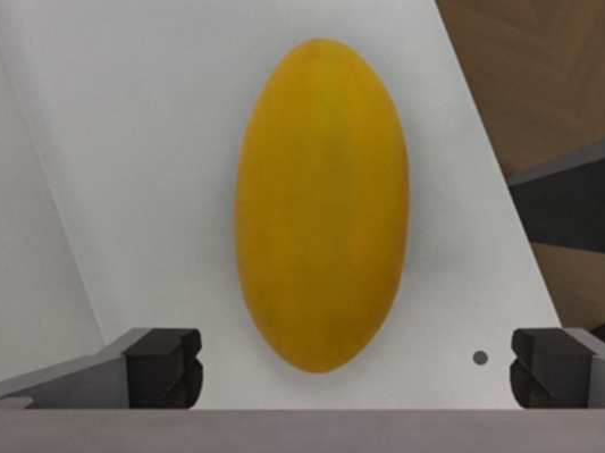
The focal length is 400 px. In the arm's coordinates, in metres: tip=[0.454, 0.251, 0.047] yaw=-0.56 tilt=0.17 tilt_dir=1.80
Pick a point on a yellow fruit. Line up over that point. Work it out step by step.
Yellow fruit: at (338, 119)
Where the gripper would land: (364, 327)
Gap right in the image ≈ -0.007 m
Gap up in the image ≈ 0.062 m
Image right, in the arm's axes = (cos(yaw), sin(yaw)) = (cos(-0.56), sin(-0.56)) = (0.847, -0.531)
Image up, in the arm's axes = (-sin(yaw), cos(yaw)) = (0.531, 0.847)
Move = gap right * image right + gap up * image up = -0.007 * (0.847, -0.531) + 0.062 * (0.531, 0.847) = (0.027, 0.056) m
Target = tip + move = (0.454, 0.251) + (0.027, 0.056) = (0.481, 0.307) m
Length of the move = sqrt(0.027^2 + 0.056^2) = 0.062 m
Lined up to begin with (within 0.02 m)? 0.062 >= 0.02, so no
